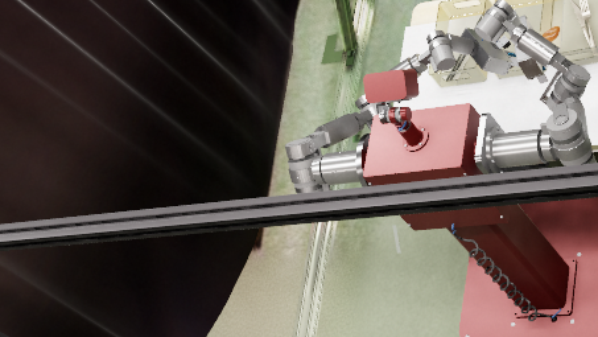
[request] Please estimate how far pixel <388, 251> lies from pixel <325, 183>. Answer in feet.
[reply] 4.0
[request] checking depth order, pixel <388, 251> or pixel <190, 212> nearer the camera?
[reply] pixel <190, 212>
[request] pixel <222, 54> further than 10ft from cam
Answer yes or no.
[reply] Yes
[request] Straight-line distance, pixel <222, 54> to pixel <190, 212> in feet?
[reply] 8.4
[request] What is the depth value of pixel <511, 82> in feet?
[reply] 13.4
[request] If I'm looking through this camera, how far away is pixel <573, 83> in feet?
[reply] 11.7
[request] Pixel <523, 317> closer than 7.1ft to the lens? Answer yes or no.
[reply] No
